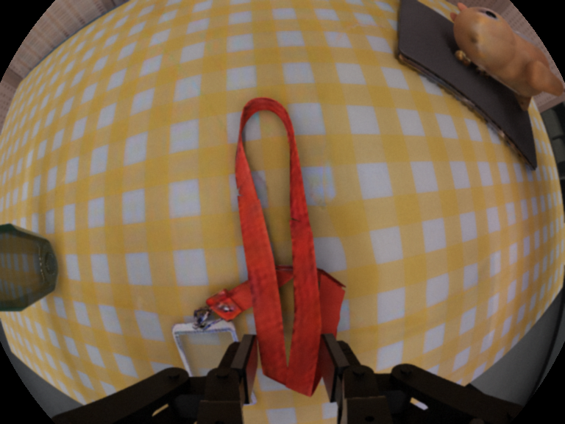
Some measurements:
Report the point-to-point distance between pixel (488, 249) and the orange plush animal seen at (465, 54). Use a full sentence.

The distance of pixel (488, 249) from the orange plush animal seen at (465, 54) is about 25.4 cm.

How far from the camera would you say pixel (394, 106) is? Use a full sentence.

From the lens, pixel (394, 106) is about 17.2 cm away.

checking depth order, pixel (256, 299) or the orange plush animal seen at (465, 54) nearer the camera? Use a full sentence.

Of the two, pixel (256, 299) and the orange plush animal seen at (465, 54), the one nearest the camera is pixel (256, 299).

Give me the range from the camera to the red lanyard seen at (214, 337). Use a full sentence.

The range from the camera to the red lanyard seen at (214, 337) is 14.8 cm.

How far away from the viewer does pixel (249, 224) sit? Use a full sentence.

Along the camera's viewing axis, pixel (249, 224) is 13.6 cm out.

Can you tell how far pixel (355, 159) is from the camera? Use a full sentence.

Looking through the camera, pixel (355, 159) is about 16.5 cm away.

